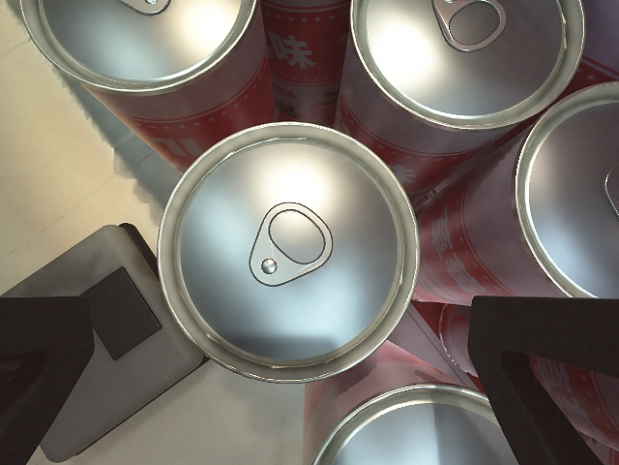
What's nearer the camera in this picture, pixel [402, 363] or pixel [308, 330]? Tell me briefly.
It looks like pixel [308, 330] is nearer.

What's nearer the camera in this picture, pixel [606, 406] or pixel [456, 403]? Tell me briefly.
It looks like pixel [456, 403] is nearer.

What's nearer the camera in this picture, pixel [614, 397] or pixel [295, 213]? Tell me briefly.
It looks like pixel [295, 213] is nearer.

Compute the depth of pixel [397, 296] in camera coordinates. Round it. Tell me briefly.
Around 0.12 meters.

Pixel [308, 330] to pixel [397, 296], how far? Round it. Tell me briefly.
Around 0.03 meters, point to point.

